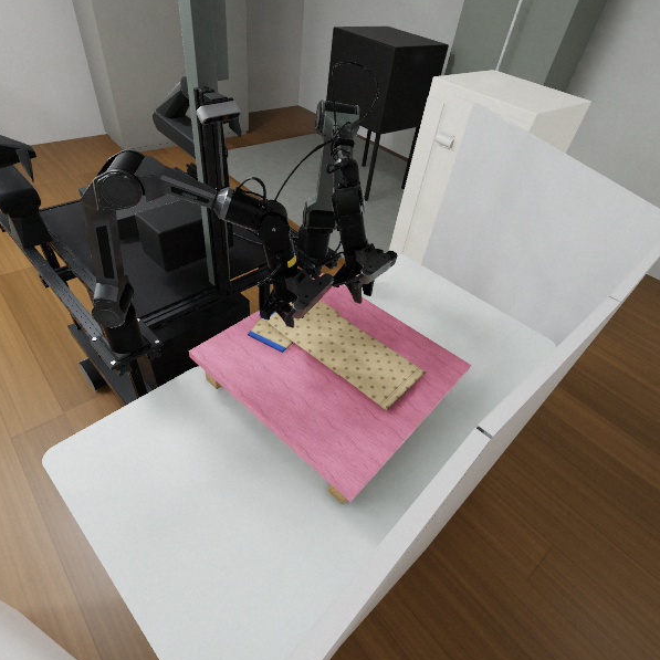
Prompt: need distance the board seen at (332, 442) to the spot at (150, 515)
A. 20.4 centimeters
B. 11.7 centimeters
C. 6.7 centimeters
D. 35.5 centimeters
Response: D.

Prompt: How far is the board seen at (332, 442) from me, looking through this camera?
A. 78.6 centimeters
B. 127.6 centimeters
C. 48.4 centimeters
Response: A.

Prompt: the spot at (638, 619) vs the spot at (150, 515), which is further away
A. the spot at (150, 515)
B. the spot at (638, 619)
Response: B.

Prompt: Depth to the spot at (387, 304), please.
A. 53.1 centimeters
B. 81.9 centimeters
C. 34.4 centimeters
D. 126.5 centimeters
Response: D.

